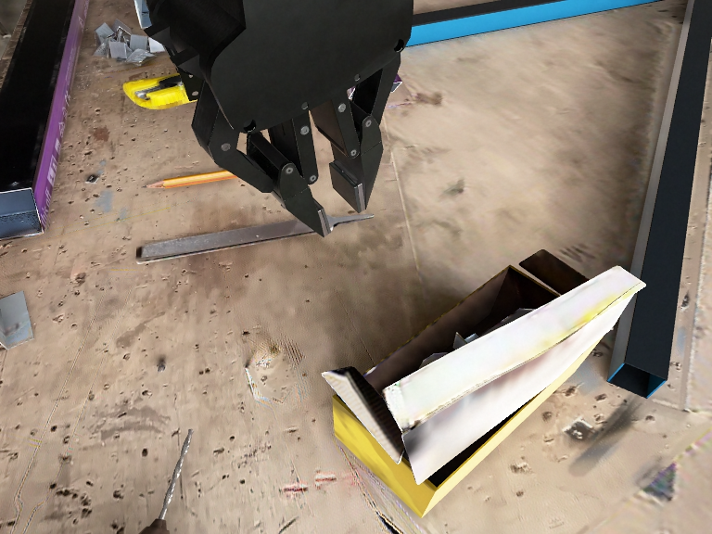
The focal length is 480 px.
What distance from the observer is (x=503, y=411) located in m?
0.23

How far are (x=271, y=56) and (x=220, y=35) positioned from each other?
1.7 centimetres

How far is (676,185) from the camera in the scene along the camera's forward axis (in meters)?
0.40

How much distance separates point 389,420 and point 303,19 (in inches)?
6.47

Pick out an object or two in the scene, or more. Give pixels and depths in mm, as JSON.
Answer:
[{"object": "yellow pencil", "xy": [180, 183], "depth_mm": 427}, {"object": "grey metal file", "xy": [274, 230], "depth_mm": 394}, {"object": "open cardboard box", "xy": [448, 422], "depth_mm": 205}, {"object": "yellow utility knife", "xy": [162, 96], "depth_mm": 442}]

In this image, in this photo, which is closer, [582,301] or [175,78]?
[582,301]

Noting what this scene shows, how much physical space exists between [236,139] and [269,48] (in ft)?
0.16

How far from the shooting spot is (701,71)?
0.52 m

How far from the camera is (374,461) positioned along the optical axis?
0.869 ft

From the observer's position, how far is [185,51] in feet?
0.53

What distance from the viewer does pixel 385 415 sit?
0.713 feet

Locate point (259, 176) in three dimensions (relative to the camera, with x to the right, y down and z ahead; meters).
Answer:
(-0.044, -0.041, 0.217)

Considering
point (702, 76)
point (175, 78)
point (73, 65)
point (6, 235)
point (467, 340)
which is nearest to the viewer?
point (467, 340)

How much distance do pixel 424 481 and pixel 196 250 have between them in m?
0.25

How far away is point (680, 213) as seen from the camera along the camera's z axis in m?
0.38

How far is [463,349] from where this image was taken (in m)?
0.21

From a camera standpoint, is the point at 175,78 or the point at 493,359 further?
the point at 175,78

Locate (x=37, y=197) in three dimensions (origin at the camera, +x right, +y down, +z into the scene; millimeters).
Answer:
(-261, -57, 395)
